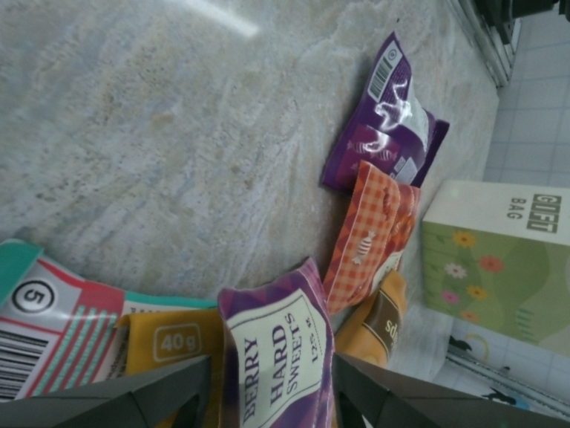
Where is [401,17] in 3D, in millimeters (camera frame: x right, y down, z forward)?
(112, -188, 274)

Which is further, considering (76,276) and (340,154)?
(340,154)

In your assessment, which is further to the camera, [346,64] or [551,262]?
[551,262]

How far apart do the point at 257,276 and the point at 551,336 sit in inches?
17.70

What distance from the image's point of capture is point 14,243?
0.096 m

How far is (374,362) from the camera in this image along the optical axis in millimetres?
265

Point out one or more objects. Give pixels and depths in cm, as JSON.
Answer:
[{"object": "orange candy bag", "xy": [361, 238], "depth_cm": 24.3}, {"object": "purple candy bag", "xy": [377, 132], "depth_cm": 24.5}]

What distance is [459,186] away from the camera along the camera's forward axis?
44.4cm

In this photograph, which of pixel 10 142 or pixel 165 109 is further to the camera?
pixel 165 109

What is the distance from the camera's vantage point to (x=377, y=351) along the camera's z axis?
26.7 centimetres

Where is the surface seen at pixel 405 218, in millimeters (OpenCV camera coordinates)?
(121, 5, 287)

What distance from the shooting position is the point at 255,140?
174 millimetres

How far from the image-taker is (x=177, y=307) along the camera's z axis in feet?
0.466

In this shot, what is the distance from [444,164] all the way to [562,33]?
523 millimetres

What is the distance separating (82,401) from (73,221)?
9.0 centimetres

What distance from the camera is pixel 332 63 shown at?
21.3cm

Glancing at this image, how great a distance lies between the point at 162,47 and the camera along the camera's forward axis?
0.417 ft

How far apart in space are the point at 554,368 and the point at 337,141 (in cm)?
84.7
